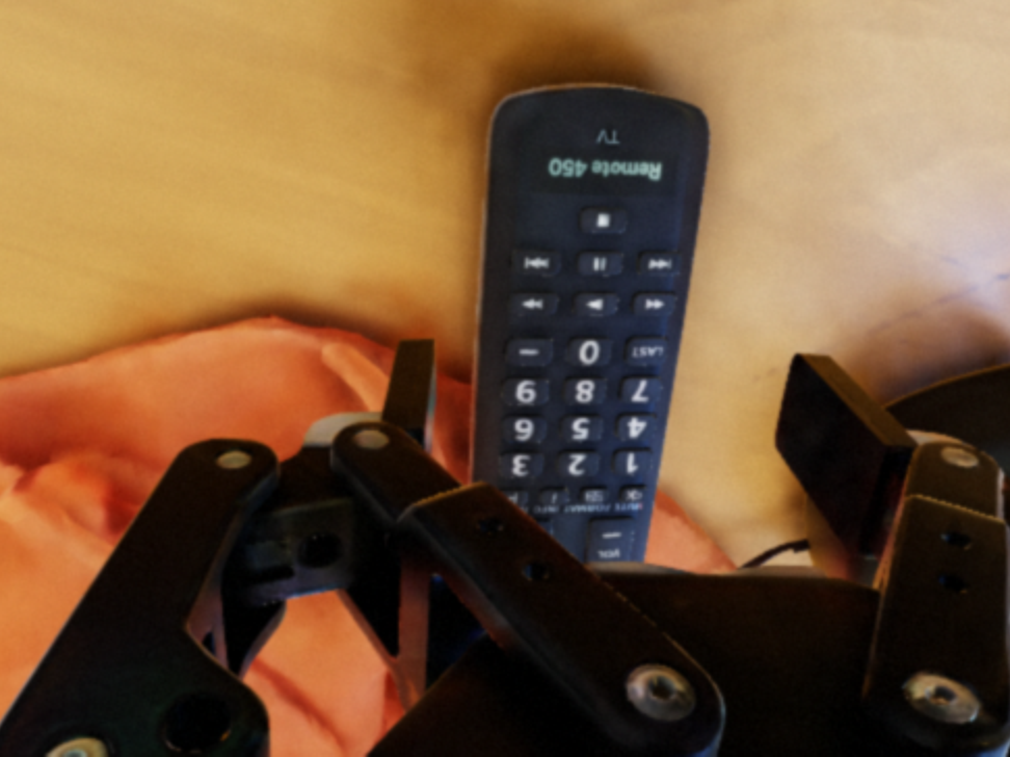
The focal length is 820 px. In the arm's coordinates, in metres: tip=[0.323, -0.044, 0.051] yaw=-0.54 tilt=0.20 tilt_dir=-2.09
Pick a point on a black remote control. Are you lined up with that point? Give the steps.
Black remote control: pixel (566, 308)
Where the gripper would land: (586, 309)
Offset right in the image ≈ -0.005 m
Offset up in the image ≈ -0.001 m
Image right, in the arm's axes = (cos(yaw), sin(yaw)) = (cos(-0.54), sin(-0.54)) = (0.858, -0.514)
Image up, in the arm's axes = (-sin(yaw), cos(yaw)) = (0.514, 0.858)
Move = offset right · image right + offset up · image up = -0.005 · (0.858, -0.514) + (-0.001) · (0.514, 0.858) = (-0.005, 0.002) m
Goal = tip + move = (0.323, -0.044) + (-0.005, 0.002) = (0.318, -0.042) m
Length of the move = √((-0.005)² + 0.002²) = 0.005 m
Lined up (within 0.02 m)? 0.005 < 0.02, so yes
